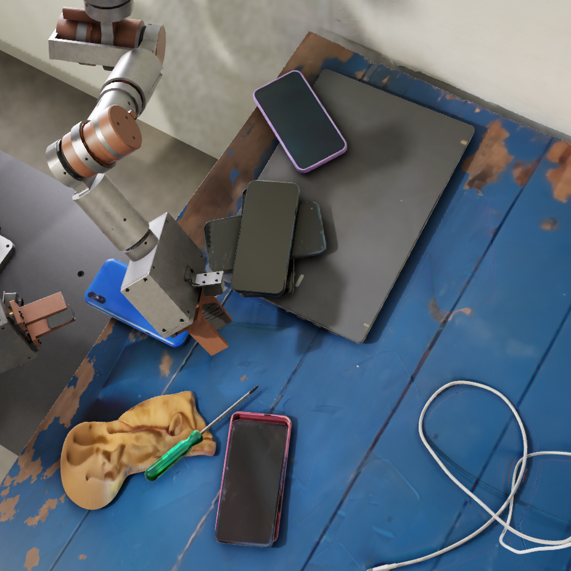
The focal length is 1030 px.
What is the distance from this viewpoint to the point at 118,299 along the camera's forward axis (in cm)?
145.2

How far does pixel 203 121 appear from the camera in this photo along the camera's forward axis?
88.16 inches

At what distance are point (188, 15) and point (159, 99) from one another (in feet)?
1.492

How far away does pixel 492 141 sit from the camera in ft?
4.885

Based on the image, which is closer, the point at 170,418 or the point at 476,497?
the point at 476,497

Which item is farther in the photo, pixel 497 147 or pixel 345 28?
pixel 345 28

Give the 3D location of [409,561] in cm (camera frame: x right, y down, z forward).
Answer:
(15.5, 34.4, 128.3)

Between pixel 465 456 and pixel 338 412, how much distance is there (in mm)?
176

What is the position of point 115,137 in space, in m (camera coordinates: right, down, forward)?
(-0.186, -0.161, 1.127)

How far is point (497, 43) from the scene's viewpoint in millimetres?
1418

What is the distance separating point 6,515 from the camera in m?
1.367

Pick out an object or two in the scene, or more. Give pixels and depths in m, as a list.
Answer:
- white charging cable (385, 568): 1.284 m
- yellow brown cloth (111, 460): 1.357 m
- dark phone screen (242, 510): 1.317 m
- green handled screwdriver (171, 454): 1.346 m

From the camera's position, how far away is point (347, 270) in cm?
141.8

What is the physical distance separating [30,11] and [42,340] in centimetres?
79.8

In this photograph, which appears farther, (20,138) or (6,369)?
(20,138)

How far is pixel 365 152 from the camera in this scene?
4.861 ft

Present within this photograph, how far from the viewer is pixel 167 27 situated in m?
1.927

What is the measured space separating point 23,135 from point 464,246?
1.397 metres
